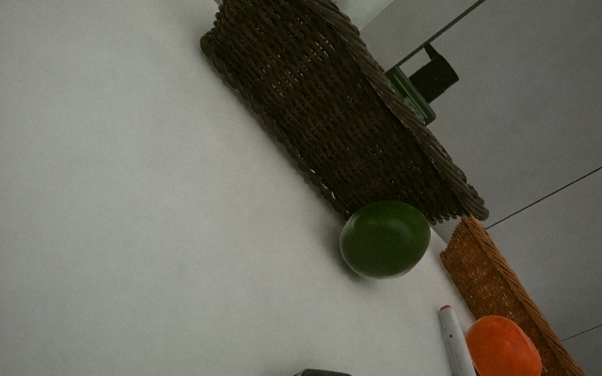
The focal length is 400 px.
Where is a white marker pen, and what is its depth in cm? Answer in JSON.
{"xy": [460, 355], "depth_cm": 35.9}
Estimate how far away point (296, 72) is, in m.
0.306
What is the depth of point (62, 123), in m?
0.161
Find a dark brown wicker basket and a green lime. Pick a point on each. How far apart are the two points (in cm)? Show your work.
Dark brown wicker basket: pixel (294, 121), depth ≈ 32.9 cm
Green lime: pixel (401, 227), depth ≈ 27.1 cm
Gap across the image ≈ 11.0 cm
Depth gap = 32.9 − 27.1 = 5.8 cm
Total distance = √(gap across the image² + depth gap²) = √(11.0² + 5.8²) = 12.4 cm
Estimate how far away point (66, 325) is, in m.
0.116
